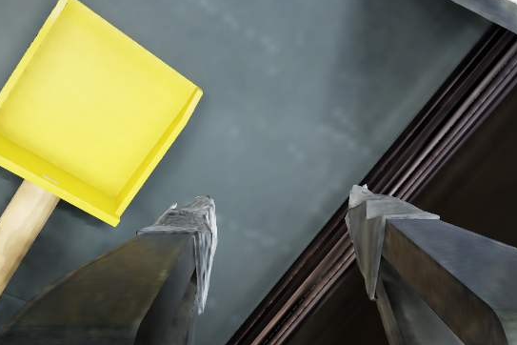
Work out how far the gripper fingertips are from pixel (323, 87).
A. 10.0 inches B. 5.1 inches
B
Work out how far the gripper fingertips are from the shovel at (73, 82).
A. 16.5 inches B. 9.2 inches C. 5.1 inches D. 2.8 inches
C
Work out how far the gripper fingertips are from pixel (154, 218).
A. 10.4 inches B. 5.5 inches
B
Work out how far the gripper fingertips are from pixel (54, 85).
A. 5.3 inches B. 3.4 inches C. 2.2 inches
A
